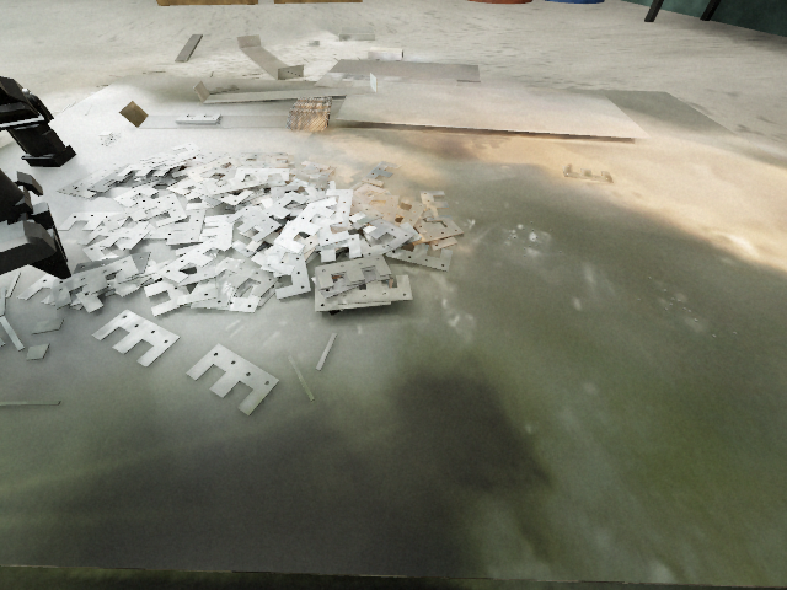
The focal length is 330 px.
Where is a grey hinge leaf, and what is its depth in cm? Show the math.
Location: (234, 375)
Opposite edges: (220, 395), (244, 359)
Apparent size = sqrt((244 - 220)^2 + (395 - 359)^2) = 43 px
Physical size ≈ 4.9 cm
Depth = focal length * physical size / apparent size = 330 * 4.9 / 43 = 37.6 cm
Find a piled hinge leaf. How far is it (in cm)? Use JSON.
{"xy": [346, 204], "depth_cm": 58.3}
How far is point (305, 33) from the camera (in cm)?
163.3
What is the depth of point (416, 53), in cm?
142.7
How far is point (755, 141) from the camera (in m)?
0.889
